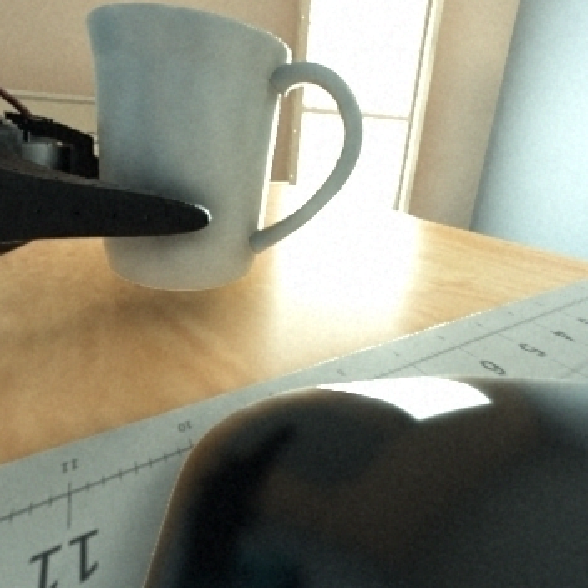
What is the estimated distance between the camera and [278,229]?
13.0 centimetres

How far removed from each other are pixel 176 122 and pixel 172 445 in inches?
3.62

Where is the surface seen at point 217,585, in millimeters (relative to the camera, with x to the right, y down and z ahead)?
(-10, 31, 45)

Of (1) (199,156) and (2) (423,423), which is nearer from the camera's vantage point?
(2) (423,423)

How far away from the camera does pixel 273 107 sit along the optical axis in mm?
115

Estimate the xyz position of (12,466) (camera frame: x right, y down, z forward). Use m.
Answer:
(-0.063, 0.035, 0.073)

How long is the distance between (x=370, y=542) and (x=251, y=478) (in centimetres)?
1.9

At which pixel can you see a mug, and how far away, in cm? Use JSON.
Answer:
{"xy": [192, 144], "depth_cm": 9.8}

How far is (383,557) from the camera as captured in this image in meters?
0.042

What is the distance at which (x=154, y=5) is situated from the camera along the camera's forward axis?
0.075 meters

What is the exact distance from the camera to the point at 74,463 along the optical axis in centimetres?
7.6

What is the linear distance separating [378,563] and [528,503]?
0.017 metres

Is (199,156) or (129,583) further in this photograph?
(199,156)

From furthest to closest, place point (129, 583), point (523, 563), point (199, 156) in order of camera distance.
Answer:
point (199, 156) → point (129, 583) → point (523, 563)

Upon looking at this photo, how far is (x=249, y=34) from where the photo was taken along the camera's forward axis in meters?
0.088

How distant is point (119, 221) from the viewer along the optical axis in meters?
0.093

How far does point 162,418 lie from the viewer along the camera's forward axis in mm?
90

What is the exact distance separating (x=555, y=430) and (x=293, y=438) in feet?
0.114
